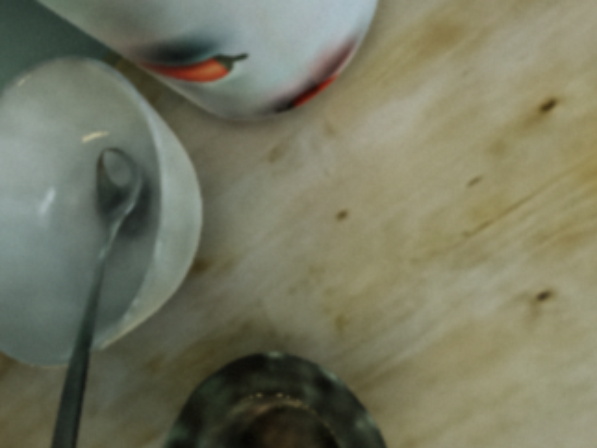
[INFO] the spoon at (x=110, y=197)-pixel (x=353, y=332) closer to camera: Pixel (x=353, y=332).
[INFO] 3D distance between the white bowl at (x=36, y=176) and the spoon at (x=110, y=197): 1.5 inches.
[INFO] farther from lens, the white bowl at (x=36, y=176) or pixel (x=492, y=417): The white bowl at (x=36, y=176).
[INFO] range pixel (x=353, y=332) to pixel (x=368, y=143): 3.8 inches.
